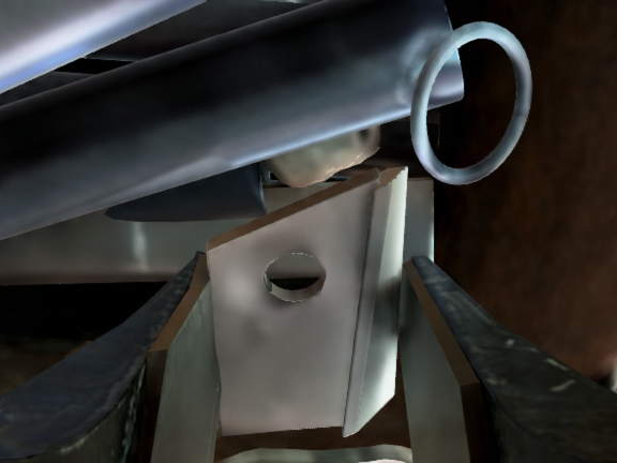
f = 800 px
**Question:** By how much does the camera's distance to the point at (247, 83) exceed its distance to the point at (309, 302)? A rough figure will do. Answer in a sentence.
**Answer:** My estimate is 5cm.

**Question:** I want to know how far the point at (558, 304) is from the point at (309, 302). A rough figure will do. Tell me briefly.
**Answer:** Around 11cm, point to point.

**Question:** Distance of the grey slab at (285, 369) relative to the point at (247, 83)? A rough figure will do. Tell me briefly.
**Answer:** Somewhere around 7cm.

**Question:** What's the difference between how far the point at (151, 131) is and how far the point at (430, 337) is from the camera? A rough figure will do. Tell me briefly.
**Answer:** Approximately 8cm.

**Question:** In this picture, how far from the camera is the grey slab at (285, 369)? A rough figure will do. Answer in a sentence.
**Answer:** It's about 14cm away.

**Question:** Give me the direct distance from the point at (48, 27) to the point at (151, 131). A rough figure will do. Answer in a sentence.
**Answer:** I'd say 4cm.

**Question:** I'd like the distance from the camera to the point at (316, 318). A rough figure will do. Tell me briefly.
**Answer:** 13cm, roughly.

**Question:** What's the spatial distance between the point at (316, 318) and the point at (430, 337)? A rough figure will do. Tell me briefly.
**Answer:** Roughly 3cm in a straight line.

